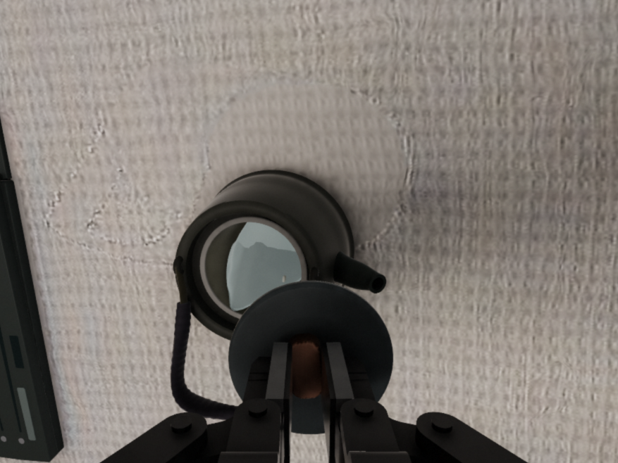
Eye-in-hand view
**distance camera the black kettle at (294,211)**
22 cm

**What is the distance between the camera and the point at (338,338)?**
16 cm

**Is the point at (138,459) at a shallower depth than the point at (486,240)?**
Yes

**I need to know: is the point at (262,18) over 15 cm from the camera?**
Yes

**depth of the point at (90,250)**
30 cm

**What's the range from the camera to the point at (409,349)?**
28 cm

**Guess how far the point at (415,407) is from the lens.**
29 cm

